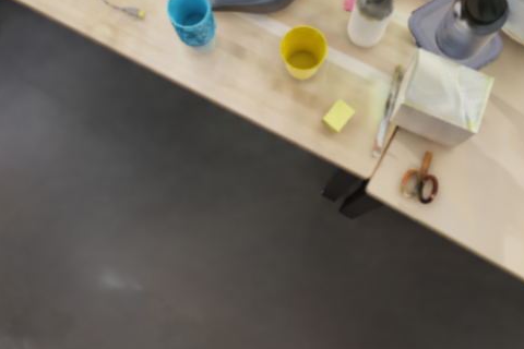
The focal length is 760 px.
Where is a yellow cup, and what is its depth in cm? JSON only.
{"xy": [301, 41], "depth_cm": 147.8}
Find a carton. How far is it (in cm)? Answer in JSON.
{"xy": [454, 112], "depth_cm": 126.9}
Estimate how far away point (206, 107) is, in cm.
251.4
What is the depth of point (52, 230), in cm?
247.8
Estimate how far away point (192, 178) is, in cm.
247.1
